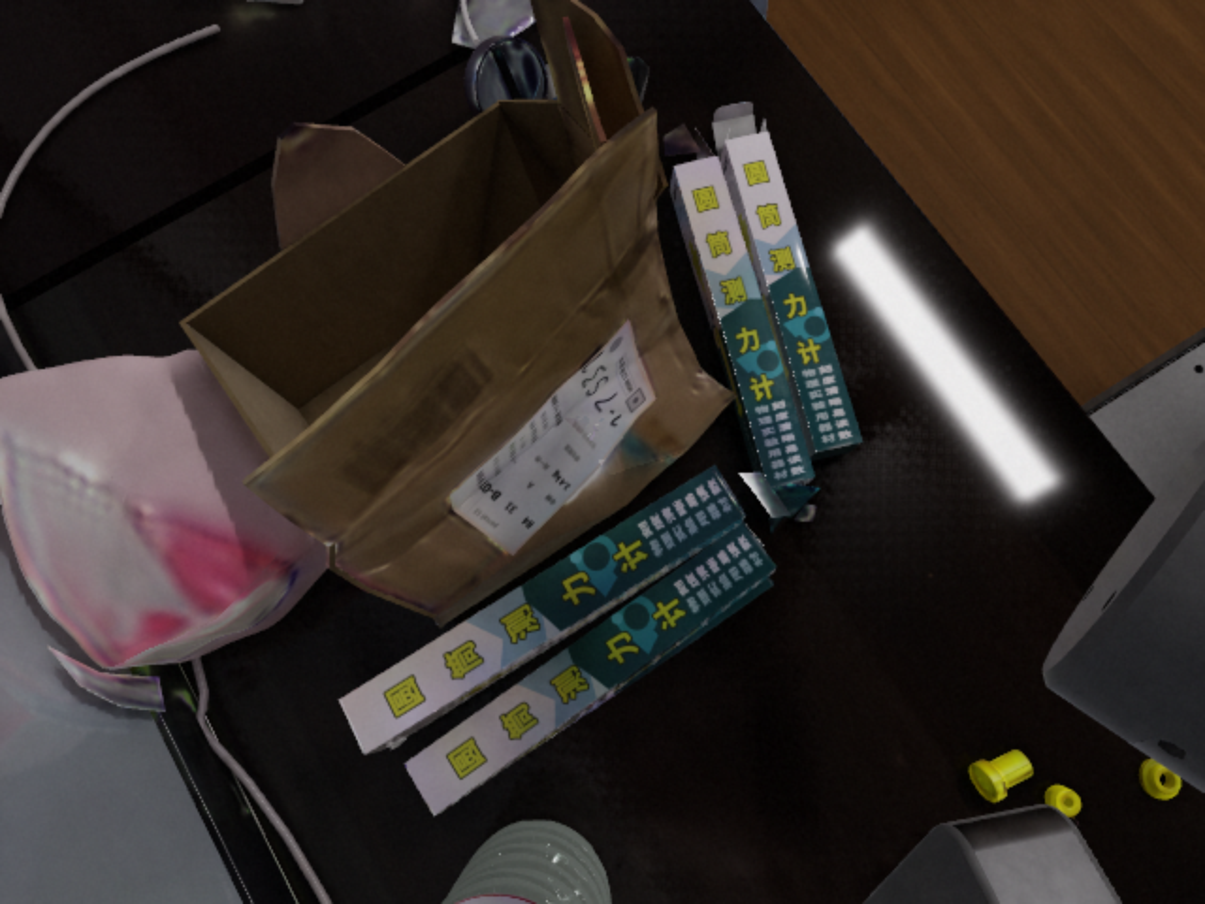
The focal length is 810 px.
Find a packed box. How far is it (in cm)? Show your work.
Location: (479, 756)
Opposite edges: (420, 791), (762, 547)
Apparent size = √((762 − 420)² + (791 − 547)²) = 420 px
Physical size ≈ 22.1 cm
Depth = focal length × physical size ÷ apparent size = 810 × 22.1 ÷ 420 = 42.6 cm
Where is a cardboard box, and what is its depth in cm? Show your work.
Location: (498, 415)
Opposite edges: (254, 433), (656, 226)
Apparent size = √((656 − 254)² + (433 − 226)²) = 452 px
Physical size ≈ 21.9 cm
Depth = focal length × physical size ÷ apparent size = 810 × 21.9 ÷ 452 = 39.2 cm
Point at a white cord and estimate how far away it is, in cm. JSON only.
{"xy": [223, 756], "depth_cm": 47.7}
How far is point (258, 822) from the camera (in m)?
0.474
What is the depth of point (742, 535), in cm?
44.6
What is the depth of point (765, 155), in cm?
53.2
